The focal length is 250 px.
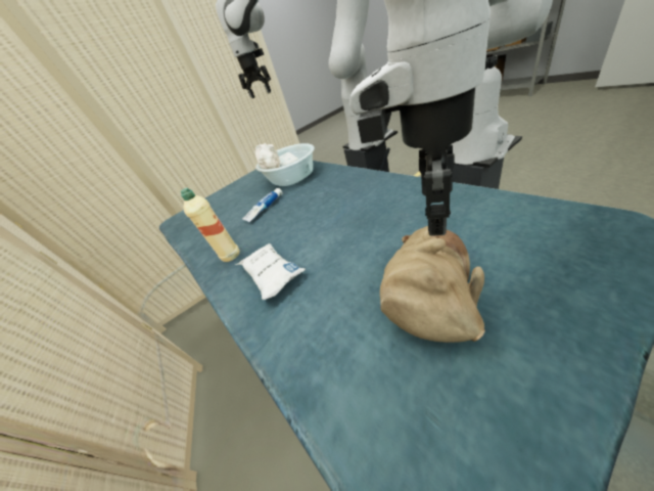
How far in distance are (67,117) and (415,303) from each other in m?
1.556

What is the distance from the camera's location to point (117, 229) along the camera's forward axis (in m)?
1.315

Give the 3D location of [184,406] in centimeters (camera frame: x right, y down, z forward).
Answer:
(-64.8, 73.2, 112.3)

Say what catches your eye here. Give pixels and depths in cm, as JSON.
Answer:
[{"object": "yellow bottle", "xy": [214, 225], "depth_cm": 67.0}, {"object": "pale blue basin", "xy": [290, 170], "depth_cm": 97.9}, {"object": "white wipes pack", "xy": [271, 282], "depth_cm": 57.1}, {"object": "brown plush toy", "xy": [439, 267], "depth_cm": 36.1}]

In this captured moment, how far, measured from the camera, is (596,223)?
48.6 cm

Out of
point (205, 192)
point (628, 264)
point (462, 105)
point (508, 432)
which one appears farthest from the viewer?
point (205, 192)

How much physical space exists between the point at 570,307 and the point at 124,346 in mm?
1338

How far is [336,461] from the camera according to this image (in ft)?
1.059

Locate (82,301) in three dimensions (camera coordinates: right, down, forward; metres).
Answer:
(-0.873, 0.199, 0.881)

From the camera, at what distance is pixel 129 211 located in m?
1.312

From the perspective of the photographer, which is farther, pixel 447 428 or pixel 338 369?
pixel 338 369

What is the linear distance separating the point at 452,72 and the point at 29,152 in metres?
1.611

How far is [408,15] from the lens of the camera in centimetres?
20.6

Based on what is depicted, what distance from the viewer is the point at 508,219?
21.96 inches

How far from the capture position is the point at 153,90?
4.078 ft

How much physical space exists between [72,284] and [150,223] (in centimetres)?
58.9

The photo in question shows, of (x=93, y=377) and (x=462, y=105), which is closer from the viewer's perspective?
(x=462, y=105)

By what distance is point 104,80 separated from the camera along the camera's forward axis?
1099 mm
